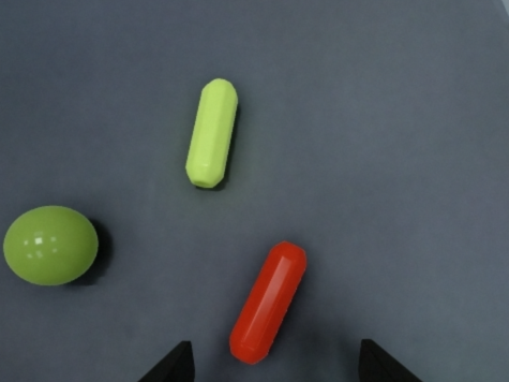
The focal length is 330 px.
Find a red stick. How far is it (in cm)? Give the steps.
Pixel: (272, 281)
Opposite edges: (241, 360), (295, 245)
Span in the image = √((295 − 241)² + (360 − 245)²) = 127 px
Real span ≈ 5.4 cm
Distance = focal length × real span / span in the image = 330 × 5.4 / 127 = 14.0 cm
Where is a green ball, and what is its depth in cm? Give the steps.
Pixel: (69, 254)
Opposite edges: (50, 206), (50, 285)
Span in the image = 285 − 206 = 79 px
Real span ≈ 3.4 cm
Distance = focal length × real span / span in the image = 330 × 3.4 / 79 = 14.2 cm
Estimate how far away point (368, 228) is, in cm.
16.5
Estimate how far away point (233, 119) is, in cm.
16.8
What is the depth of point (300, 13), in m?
0.192
